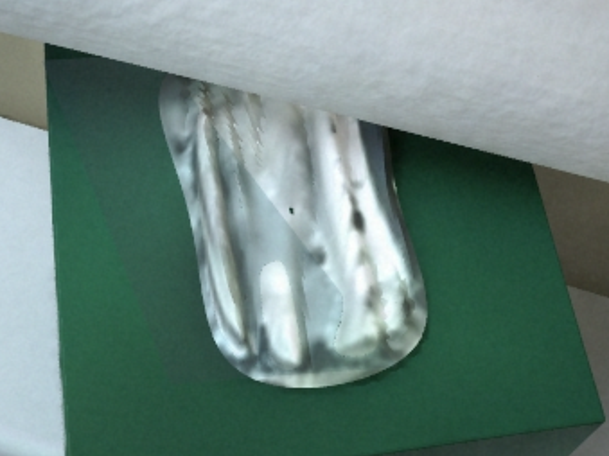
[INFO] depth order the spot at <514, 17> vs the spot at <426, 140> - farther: The spot at <426, 140>
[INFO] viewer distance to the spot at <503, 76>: 0.261 m
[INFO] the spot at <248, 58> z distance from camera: 0.263 m
